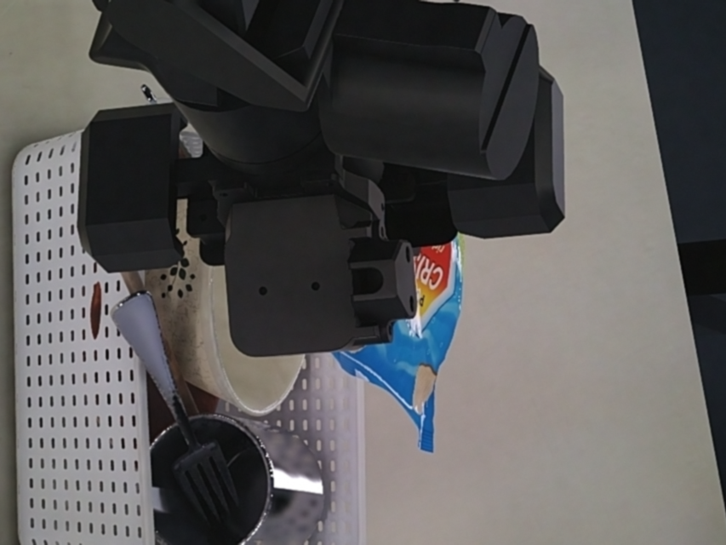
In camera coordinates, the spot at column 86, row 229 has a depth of 3.9 feet.
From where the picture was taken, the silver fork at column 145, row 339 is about 4.4 feet away.
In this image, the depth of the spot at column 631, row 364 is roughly 5.9 feet.
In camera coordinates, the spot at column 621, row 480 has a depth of 5.9 feet.
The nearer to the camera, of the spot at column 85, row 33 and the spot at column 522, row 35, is the spot at column 522, row 35.
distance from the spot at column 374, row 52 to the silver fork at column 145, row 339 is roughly 1.0 feet
